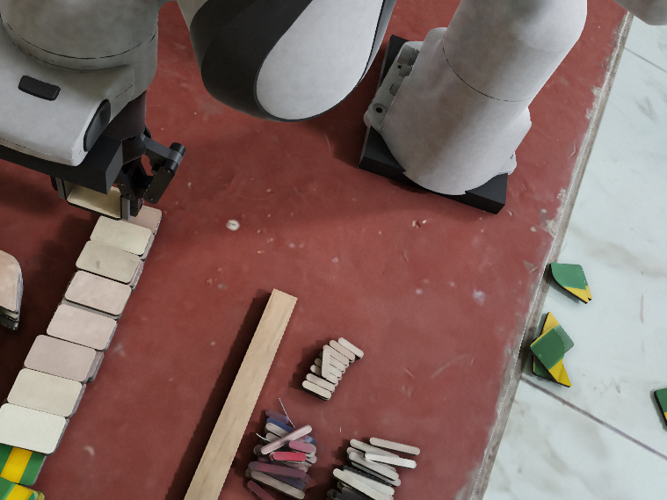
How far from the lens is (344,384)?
2.032 feet

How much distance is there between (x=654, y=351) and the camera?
2.431ft

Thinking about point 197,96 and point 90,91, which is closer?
point 90,91

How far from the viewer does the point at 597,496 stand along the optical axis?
2.097ft

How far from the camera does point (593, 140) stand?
88.5 centimetres

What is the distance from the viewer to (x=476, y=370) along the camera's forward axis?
0.66 meters

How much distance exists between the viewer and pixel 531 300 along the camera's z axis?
72.0 cm

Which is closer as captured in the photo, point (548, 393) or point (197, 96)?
point (548, 393)

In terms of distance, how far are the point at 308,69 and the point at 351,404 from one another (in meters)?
0.37

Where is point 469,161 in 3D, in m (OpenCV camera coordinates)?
(0.145, -0.094, 0.701)

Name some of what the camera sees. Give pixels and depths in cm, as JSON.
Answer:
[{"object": "light wooden strip", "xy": [241, 409], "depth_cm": 57.3}]

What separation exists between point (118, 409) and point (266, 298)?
0.541 ft

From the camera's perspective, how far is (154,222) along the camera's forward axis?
0.64 metres

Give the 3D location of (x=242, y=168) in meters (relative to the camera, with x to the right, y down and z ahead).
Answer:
(-0.095, -0.086, 0.706)

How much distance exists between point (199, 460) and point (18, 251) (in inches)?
9.69

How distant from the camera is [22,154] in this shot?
1.341 ft

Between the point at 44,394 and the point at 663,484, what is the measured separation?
0.59 metres

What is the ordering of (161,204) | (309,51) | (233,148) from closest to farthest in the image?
(309,51)
(161,204)
(233,148)
